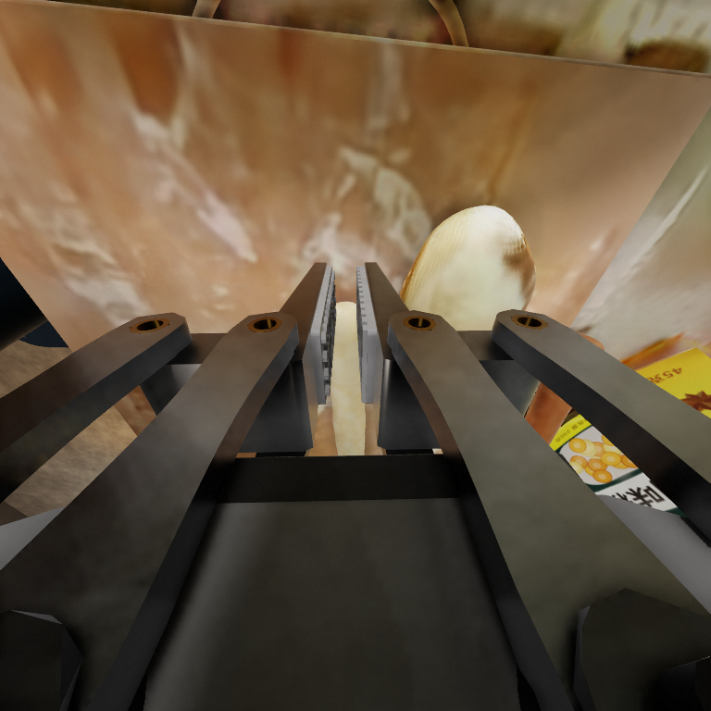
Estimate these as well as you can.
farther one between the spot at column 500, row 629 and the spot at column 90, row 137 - the spot at column 90, row 137
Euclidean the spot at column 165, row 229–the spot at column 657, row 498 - 450 mm
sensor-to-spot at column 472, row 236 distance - 110 mm
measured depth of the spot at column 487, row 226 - 108 mm
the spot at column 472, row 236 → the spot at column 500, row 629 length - 120 mm
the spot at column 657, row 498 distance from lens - 259 mm
